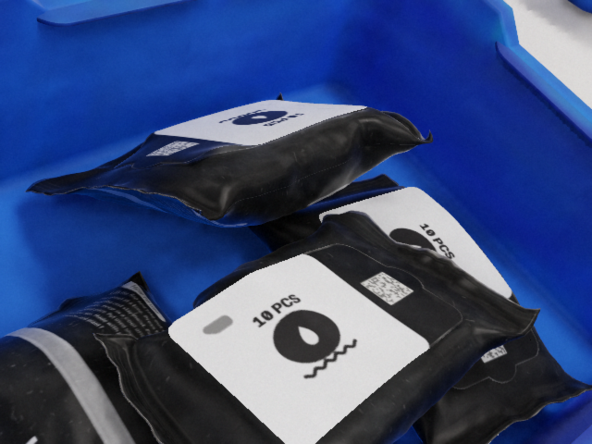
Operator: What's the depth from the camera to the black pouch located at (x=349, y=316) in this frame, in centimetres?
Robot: 28.7
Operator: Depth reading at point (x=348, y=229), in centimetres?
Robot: 34.4
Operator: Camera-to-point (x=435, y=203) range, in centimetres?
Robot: 37.7
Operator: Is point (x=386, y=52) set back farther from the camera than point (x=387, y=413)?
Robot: Yes.
